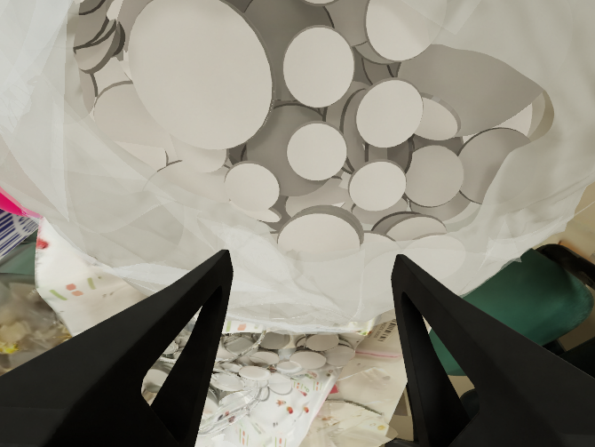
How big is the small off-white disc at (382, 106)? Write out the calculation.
Actual size ≈ 2.9 cm
Edges: (366, 90), (411, 134)
Apparent size = √((411 − 366)² + (134 − 90)²) = 63 px
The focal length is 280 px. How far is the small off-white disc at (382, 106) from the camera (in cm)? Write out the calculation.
Distance from the camera = focal length × actual size / apparent size = 280 × 2.9 / 63 = 12.9 cm
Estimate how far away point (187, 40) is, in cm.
11.0
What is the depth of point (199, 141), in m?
0.13
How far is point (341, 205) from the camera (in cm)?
18.8
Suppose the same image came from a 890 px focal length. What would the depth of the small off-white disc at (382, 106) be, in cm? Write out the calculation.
Distance from the camera = focal length × actual size / apparent size = 890 × 2.9 / 63 = 41.0 cm
